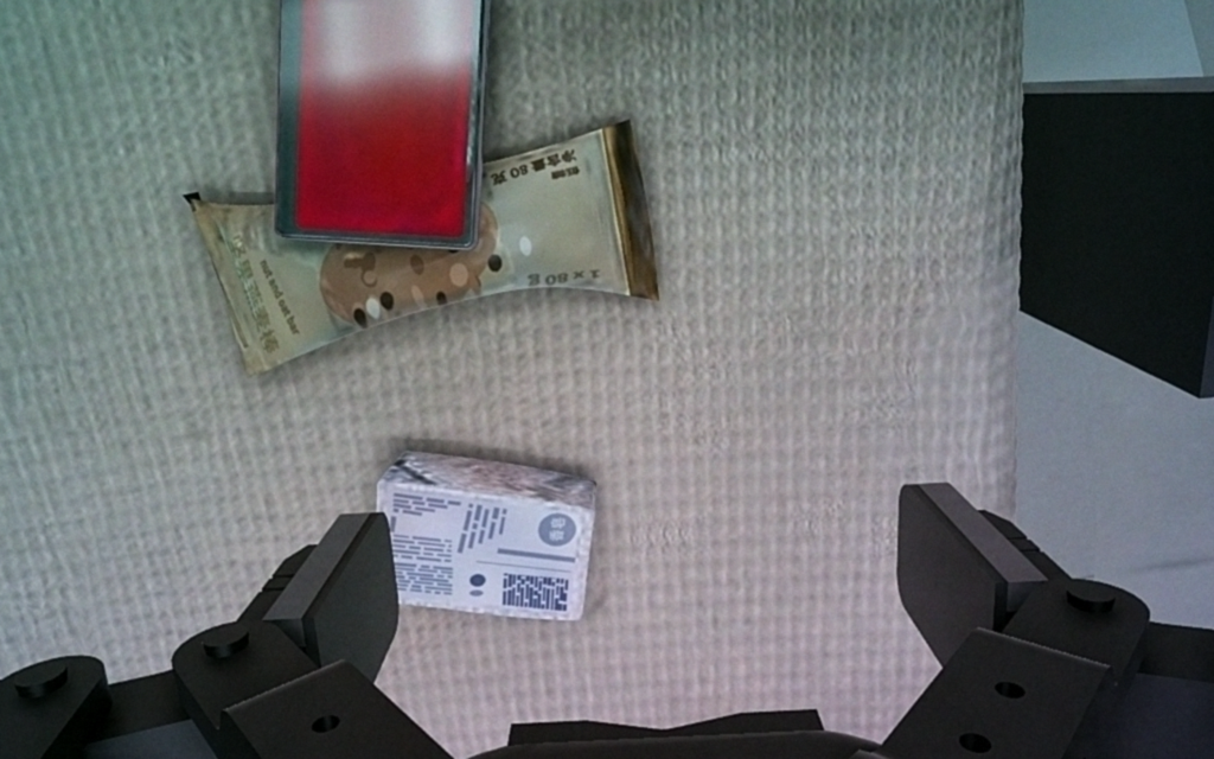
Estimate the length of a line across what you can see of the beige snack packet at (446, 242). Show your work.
Real size ~ 18.4 cm
Edges: (220, 285), (647, 205)
Size in pixels = sqrt((647 - 220)**2 + (285 - 205)**2) = 434 px
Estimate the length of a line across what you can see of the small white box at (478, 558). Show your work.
Real size ~ 6.9 cm
Edges: (473, 611), (490, 461)
Size in pixels = sqrt((490 - 473)**2 + (611 - 461)**2) = 151 px
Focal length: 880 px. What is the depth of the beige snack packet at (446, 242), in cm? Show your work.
Depth = focal length * real size / size in pixels = 880 * 18.4 / 434 = 37.3 cm
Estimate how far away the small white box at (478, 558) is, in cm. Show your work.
Depth = focal length * real size / size in pixels = 880 * 6.9 / 151 = 40.2 cm
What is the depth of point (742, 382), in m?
0.41
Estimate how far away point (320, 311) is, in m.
0.36
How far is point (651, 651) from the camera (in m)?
0.45
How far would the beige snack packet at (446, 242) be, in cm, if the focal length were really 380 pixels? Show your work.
Depth = focal length * real size / size in pixels = 380 * 18.4 / 434 = 16.1 cm
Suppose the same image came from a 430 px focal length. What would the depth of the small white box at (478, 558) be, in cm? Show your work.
Depth = focal length * real size / size in pixels = 430 * 6.9 / 151 = 19.6 cm
